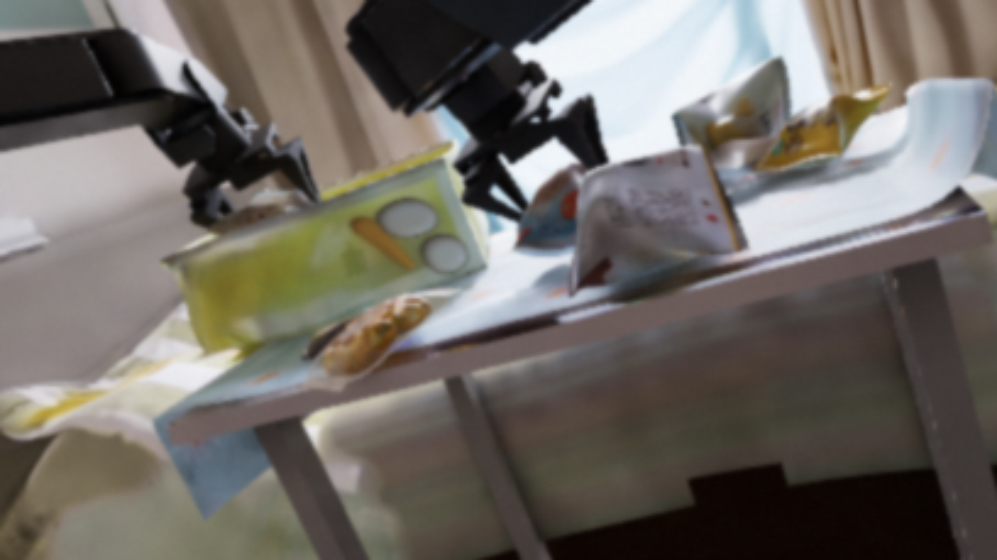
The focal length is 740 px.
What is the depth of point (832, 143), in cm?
62.2
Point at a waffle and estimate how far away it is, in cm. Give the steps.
Pixel: (353, 363)
Endpoints: (313, 388), (427, 288)
Span in pixels = √((427 − 313)² + (388 − 288)²) = 152 px
Physical span ≈ 11.4 cm
Distance = focal length × physical span / span in pixels = 740 × 11.4 / 152 = 55.5 cm
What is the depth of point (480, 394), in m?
1.010
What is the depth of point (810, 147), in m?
0.635
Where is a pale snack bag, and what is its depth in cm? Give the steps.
Pixel: (704, 128)
Endpoints: (674, 123), (791, 93)
Span in pixels = √((791 − 674)² + (123 − 93)²) = 121 px
Physical span ≈ 12.4 cm
Distance = focal length × physical span / span in pixels = 740 × 12.4 / 121 = 75.8 cm
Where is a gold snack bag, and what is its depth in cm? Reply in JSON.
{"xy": [797, 143], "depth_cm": 65.2}
